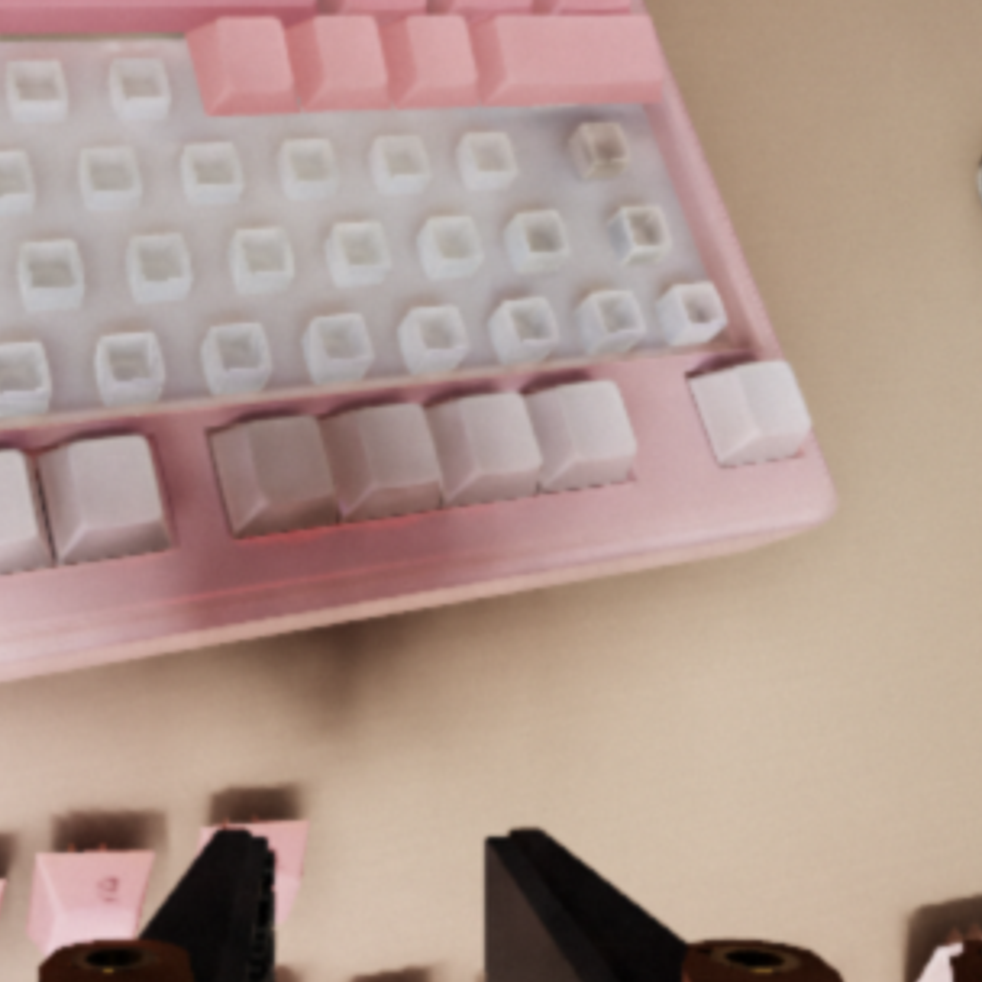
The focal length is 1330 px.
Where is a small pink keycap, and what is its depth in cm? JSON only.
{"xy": [247, 79], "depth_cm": 23.9}
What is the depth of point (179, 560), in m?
0.208
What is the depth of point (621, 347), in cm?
25.5
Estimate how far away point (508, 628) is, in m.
0.257
